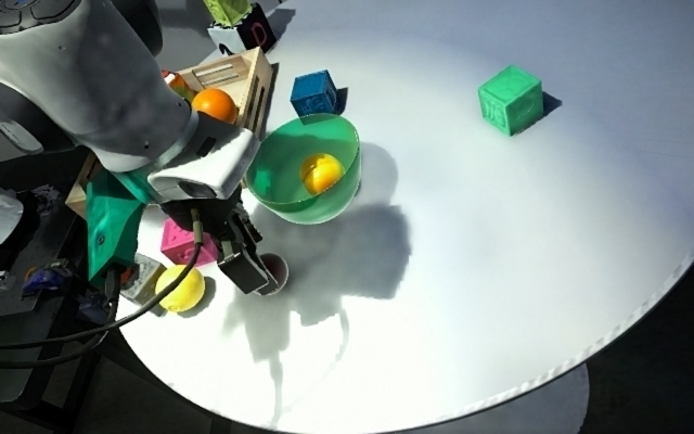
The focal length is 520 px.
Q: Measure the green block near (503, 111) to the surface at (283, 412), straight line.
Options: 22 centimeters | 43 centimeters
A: 43 centimeters
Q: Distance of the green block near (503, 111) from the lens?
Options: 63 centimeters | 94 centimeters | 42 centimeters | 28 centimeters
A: 63 centimeters
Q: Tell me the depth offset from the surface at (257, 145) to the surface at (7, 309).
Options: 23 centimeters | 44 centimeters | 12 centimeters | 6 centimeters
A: 44 centimeters
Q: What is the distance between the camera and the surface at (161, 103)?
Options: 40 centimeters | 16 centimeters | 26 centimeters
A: 40 centimeters
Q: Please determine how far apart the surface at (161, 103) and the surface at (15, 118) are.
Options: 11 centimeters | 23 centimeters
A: 11 centimeters
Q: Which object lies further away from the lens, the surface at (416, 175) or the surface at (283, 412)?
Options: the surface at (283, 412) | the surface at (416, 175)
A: the surface at (416, 175)
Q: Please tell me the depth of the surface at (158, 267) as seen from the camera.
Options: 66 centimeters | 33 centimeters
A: 66 centimeters
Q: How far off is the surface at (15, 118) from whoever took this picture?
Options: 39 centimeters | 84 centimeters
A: 39 centimeters
